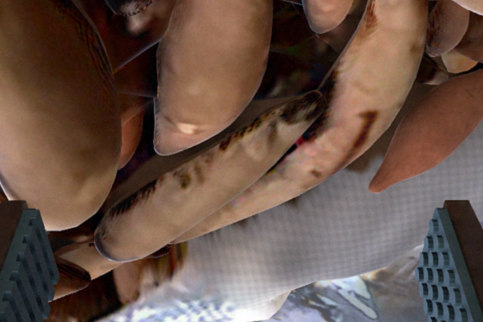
### side-to-side offset of point (x=290, y=142) from fingertips
Right by 0.7 inches

### Say how far the tool tip is from point (x=289, y=205).
~4.5 inches

### how far till the fingertips are even with the sweet potato at pixel (x=214, y=32)
~2.0 inches

### tool tip to point (x=209, y=29), distance please
~2.1 inches

### If the hand keeps moving straight where it points, how far until the fingertips are level with point (x=290, y=142)?
~2.4 inches

